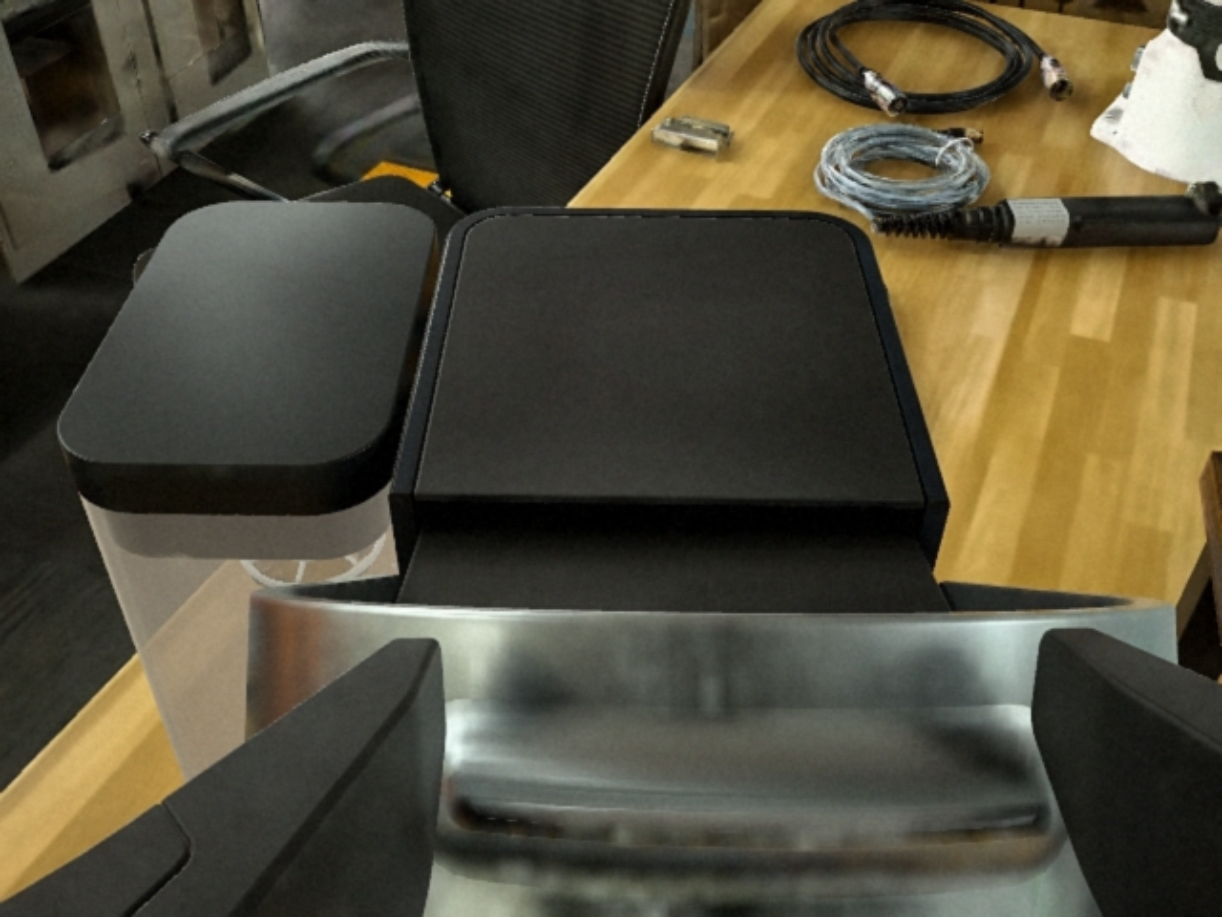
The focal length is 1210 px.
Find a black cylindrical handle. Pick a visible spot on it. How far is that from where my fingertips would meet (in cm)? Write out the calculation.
Where the fingertips would meet: pixel (716, 688), depth ≈ 11.0 cm
Black cylindrical handle: pixel (1194, 207), depth ≈ 92.9 cm
Forward = object depth − fingertip depth = 92.9 − 11.0 = 81.9 cm
Right of the fingertips ≈ 43.7 cm
Down from the fingertips ≈ -21.3 cm
Distance = √(forward² + right² + down²) = √(81.9² + 43.7² + (-21.3)²) = 95.2 cm
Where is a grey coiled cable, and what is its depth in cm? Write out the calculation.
Pixel: (850, 182)
Edges: (823, 171), (988, 171)
Size in pixels = 988 − 823 = 165 px
Actual size ≈ 13.6 cm
Depth = focal length × actual size ÷ size in pixels = 1210 × 13.6 ÷ 165 = 99.7 cm
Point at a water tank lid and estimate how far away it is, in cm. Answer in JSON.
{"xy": [327, 297], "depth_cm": 31.6}
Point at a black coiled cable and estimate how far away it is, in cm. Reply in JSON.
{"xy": [862, 94], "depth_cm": 114.3}
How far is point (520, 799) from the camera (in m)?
0.10
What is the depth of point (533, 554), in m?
0.25
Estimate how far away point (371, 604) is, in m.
0.12
